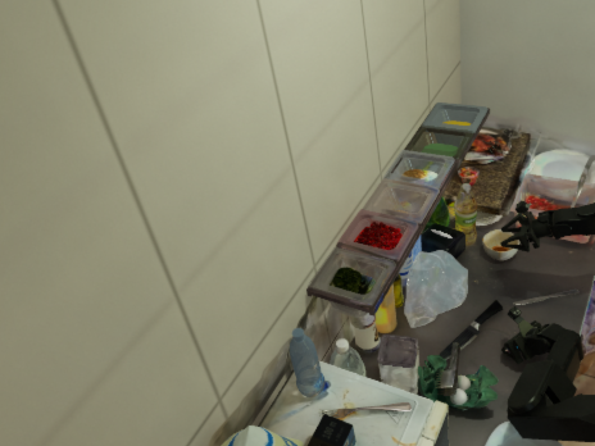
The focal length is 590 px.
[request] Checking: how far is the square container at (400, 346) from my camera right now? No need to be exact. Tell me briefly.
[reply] The square container at (400, 346) sits about 1.7 metres away.
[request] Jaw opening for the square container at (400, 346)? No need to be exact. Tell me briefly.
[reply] About 0.1 metres, judging by the image.
